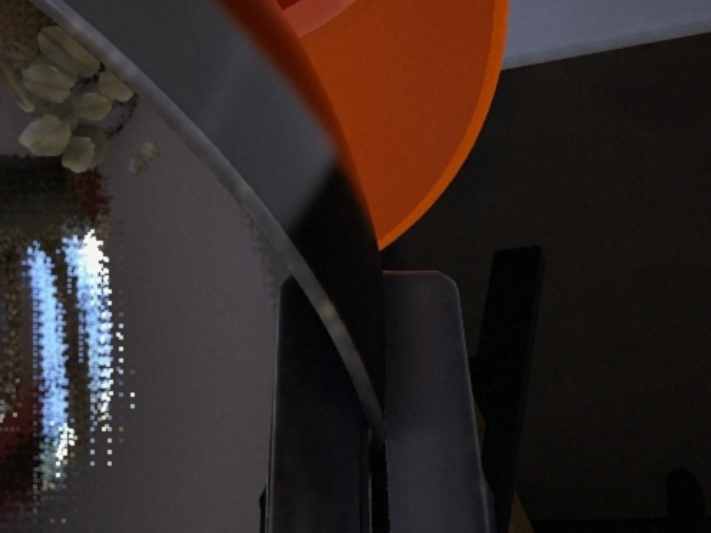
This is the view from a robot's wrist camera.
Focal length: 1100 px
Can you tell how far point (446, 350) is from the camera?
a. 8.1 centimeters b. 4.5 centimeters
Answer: a.
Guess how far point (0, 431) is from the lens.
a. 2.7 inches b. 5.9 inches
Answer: b.
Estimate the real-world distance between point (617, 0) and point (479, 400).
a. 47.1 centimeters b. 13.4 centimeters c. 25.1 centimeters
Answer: a.
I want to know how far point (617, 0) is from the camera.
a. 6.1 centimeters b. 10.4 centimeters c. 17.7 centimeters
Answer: c.
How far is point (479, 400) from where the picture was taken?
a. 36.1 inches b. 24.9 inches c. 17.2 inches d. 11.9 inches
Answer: b.
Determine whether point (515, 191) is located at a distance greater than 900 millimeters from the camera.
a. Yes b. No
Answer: a.
